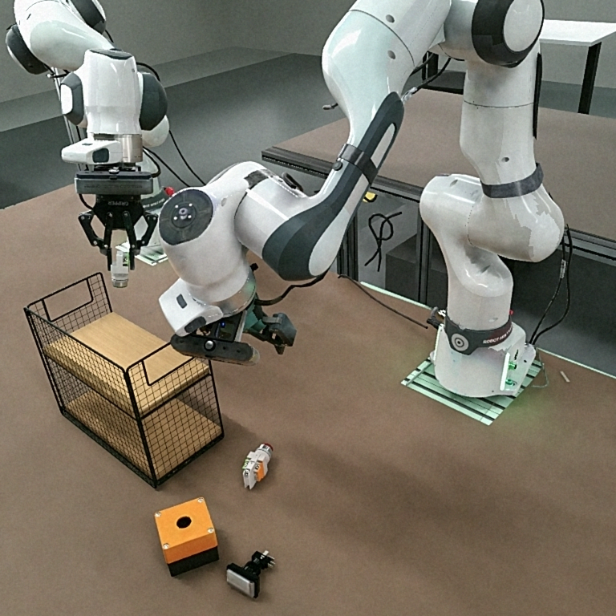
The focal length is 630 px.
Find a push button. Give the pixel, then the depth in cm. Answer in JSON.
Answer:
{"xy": [257, 460], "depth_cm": 106.2}

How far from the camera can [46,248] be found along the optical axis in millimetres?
1896

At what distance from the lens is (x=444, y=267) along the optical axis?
8.134ft

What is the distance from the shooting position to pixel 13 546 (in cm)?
98.7

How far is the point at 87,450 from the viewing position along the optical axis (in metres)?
1.158

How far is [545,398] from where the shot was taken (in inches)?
47.59

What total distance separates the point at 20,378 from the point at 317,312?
2.201 ft

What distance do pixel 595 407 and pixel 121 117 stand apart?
0.984 meters

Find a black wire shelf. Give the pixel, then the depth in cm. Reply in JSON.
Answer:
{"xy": [150, 418], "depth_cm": 119.0}

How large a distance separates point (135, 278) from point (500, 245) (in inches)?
41.05

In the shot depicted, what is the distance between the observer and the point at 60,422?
1.228m

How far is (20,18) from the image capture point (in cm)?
121.1

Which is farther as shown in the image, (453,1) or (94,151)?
(94,151)

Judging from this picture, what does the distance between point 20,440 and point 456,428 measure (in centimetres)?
81.2

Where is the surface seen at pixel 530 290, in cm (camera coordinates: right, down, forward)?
(94.1, -7.3, 267.7)

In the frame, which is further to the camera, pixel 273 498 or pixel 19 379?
pixel 19 379

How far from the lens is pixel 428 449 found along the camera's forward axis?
1112 millimetres

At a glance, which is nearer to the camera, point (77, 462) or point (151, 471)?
point (151, 471)

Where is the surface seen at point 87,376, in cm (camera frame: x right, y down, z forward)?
(-36.8, 11.4, 105.7)
